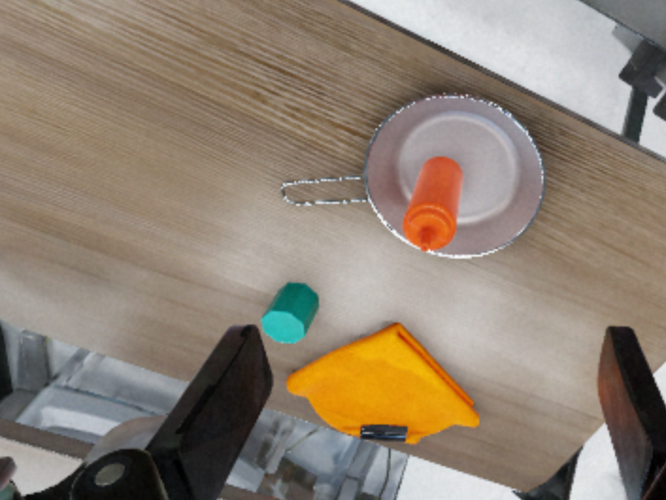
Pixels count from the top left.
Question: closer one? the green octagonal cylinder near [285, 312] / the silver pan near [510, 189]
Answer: silver pan

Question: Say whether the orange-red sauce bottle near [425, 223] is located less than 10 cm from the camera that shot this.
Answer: No.

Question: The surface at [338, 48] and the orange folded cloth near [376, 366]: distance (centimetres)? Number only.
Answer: 30.0

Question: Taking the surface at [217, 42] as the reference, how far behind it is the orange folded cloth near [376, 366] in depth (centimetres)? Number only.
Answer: 12.1

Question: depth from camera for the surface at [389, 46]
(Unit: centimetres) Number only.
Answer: 35.0

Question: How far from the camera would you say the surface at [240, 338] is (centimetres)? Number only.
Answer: 13.2

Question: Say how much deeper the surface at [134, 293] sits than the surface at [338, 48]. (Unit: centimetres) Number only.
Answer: 20.8

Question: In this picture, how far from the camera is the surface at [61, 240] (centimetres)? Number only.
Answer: 55.4

